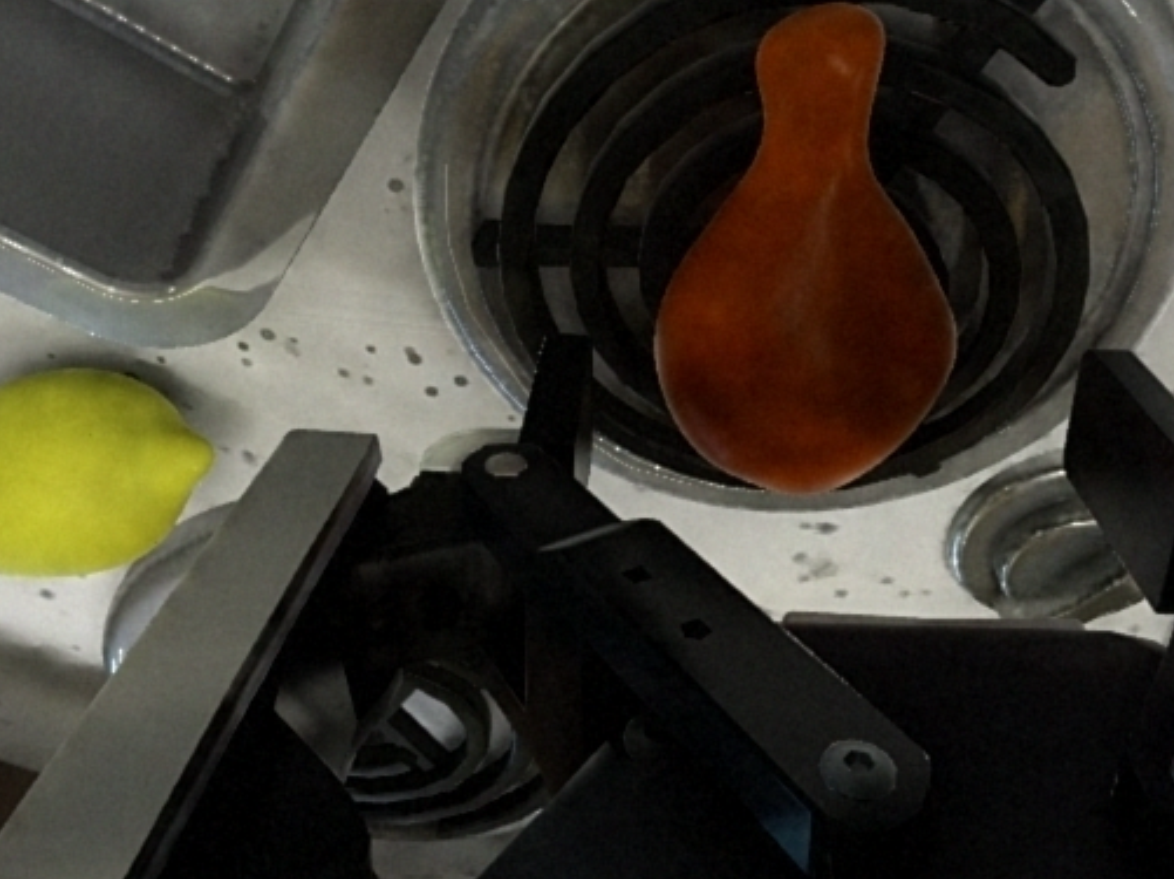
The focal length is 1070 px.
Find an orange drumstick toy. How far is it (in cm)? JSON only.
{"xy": [835, 277], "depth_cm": 15.2}
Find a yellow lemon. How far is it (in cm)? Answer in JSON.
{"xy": [59, 455], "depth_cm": 18.7}
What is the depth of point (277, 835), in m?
0.08
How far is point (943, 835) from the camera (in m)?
0.08
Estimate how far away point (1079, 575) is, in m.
0.23
